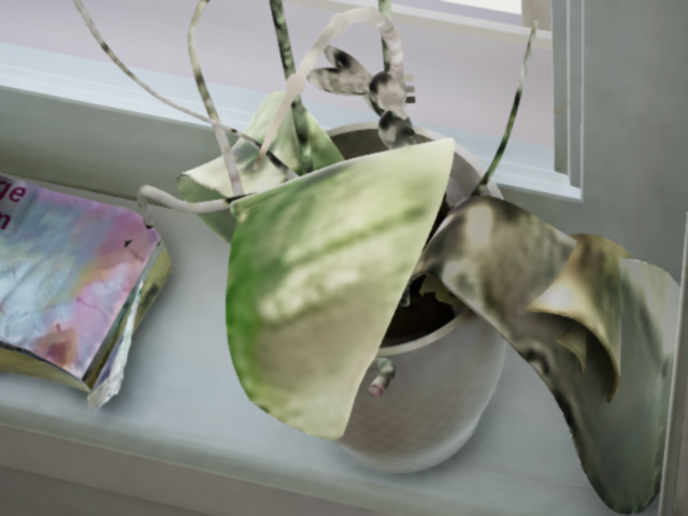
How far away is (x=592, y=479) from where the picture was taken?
572 mm

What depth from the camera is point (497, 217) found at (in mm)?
549

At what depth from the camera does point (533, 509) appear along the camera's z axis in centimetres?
63.2

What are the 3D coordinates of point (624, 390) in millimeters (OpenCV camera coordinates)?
(87, 41, 567)

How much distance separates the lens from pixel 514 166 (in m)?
0.637

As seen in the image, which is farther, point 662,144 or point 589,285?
point 662,144

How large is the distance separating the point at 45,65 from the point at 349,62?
253 millimetres

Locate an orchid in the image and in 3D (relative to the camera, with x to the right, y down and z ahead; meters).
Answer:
[406,312], at (0.019, 0.016, 0.556)

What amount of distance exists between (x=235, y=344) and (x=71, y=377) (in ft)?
0.737

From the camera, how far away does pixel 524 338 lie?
0.536 m

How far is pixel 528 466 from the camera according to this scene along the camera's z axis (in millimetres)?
640

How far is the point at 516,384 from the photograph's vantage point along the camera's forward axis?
0.658m

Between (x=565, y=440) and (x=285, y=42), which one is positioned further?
(x=565, y=440)

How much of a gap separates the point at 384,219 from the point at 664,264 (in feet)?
0.721

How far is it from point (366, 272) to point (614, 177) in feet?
0.609

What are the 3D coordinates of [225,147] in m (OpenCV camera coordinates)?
(-0.037, -0.034, 0.565)

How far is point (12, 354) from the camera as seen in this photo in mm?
671
